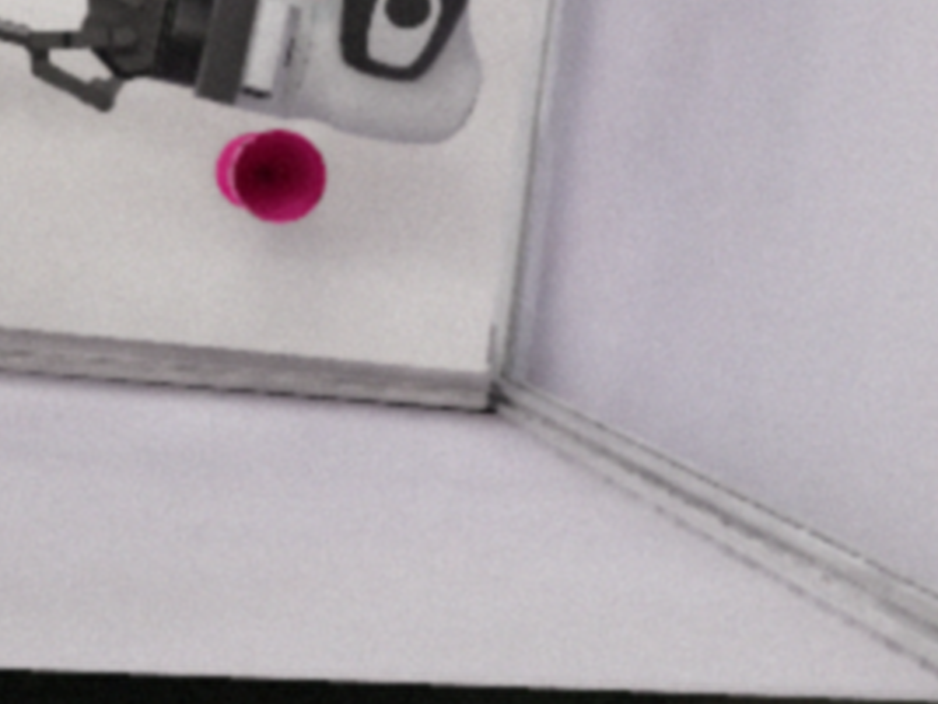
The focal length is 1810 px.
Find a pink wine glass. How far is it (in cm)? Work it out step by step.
Pixel: (250, 169)
Edges: (271, 129), (271, 219)
Apparent size = 219 - 129 = 90 px
True size ≈ 8.4 cm
Distance = focal length · true size / apparent size = 1810 · 8.4 / 90 = 168.9 cm
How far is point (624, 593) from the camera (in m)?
1.127
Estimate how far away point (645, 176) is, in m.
1.661
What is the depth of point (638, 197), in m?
1.672
